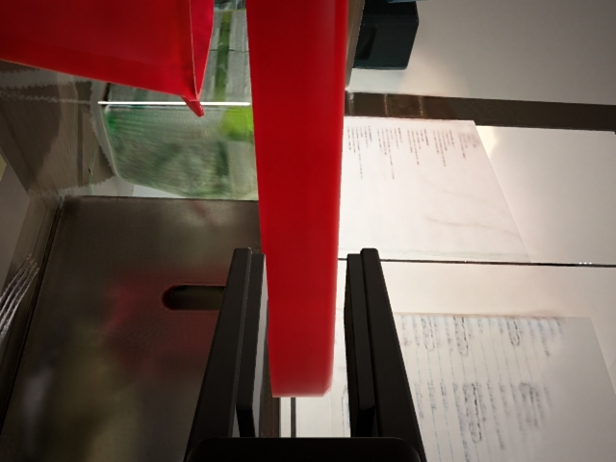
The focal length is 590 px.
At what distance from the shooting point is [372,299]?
0.123 meters

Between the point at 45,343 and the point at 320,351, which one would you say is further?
the point at 45,343

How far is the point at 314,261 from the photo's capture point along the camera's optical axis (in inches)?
6.05

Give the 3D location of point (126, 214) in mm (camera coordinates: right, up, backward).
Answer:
(-138, 13, -445)

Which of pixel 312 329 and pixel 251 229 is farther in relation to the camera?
pixel 251 229

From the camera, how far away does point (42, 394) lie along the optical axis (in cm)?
36.2

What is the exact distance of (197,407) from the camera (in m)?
0.104

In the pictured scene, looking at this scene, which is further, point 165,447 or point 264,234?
point 165,447

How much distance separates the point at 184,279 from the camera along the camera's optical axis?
1.364 feet

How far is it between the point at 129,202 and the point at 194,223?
55 mm

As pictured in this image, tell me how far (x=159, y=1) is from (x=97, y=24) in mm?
32

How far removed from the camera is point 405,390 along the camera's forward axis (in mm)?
106

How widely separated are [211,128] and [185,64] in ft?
0.893

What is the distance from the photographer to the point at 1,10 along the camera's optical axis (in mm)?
258

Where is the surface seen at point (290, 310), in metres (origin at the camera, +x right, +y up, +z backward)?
(-0.005, -0.022, -0.165)

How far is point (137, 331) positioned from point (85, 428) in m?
0.068

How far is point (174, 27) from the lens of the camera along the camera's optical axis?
25.5 cm
